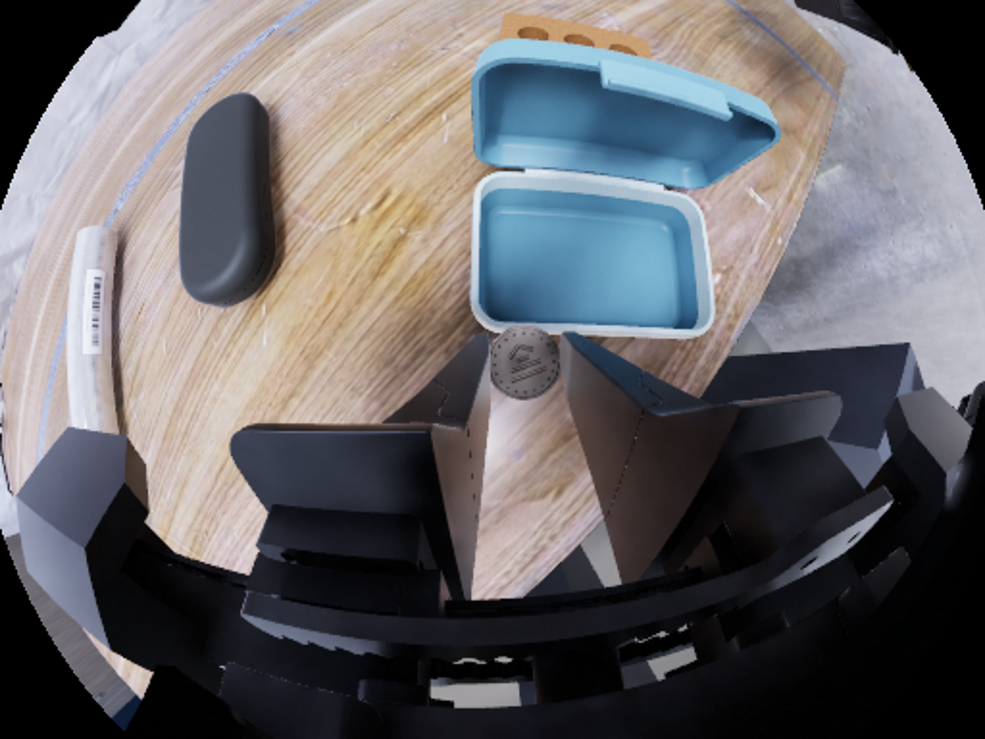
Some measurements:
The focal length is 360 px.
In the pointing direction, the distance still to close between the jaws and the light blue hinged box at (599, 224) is 9cm.
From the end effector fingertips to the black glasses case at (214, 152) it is 22cm.
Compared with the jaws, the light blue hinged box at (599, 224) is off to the right.
